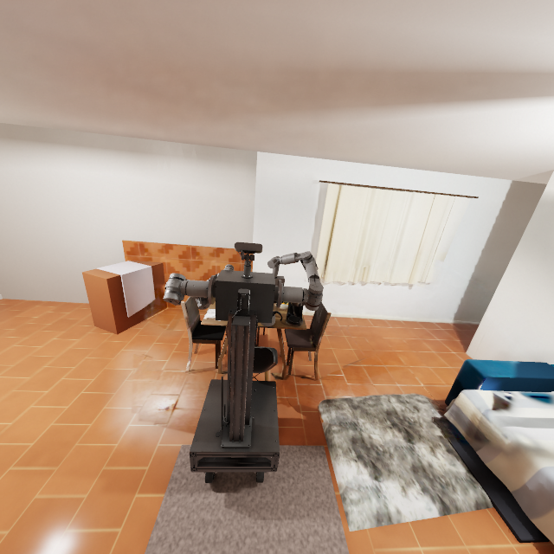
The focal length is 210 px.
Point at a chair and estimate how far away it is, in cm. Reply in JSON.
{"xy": [307, 337], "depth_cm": 226.8}
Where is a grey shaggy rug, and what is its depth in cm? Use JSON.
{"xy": [427, 473], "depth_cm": 155.2}
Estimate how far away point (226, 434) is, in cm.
129.5
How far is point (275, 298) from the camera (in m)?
1.22
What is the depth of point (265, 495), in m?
1.37
